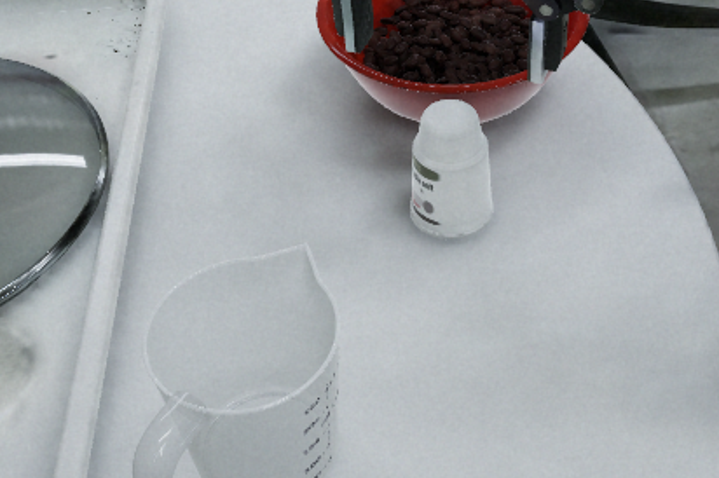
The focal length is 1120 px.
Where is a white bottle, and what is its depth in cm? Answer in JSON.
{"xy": [435, 189], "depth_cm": 58.7}
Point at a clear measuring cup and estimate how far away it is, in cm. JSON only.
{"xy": [287, 344], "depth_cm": 52.2}
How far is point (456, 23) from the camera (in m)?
0.713
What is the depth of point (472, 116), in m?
0.574
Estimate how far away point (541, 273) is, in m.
0.588
